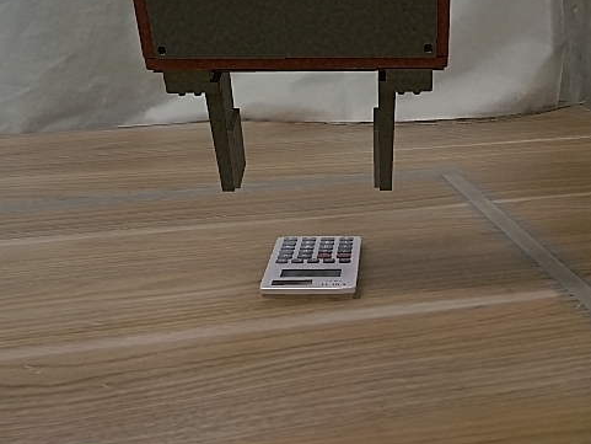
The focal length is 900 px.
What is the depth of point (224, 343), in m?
0.465
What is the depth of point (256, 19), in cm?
42.9
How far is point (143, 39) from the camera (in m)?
0.435
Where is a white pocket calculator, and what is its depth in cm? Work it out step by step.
Pixel: (333, 268)
Edge pixels: (266, 267), (357, 267)
Size in the image = 357 - 266 = 91 px
Actual size: about 5.5 cm
Depth = focal length * actual size / size in the image = 900 * 5.5 / 91 = 54.4 cm
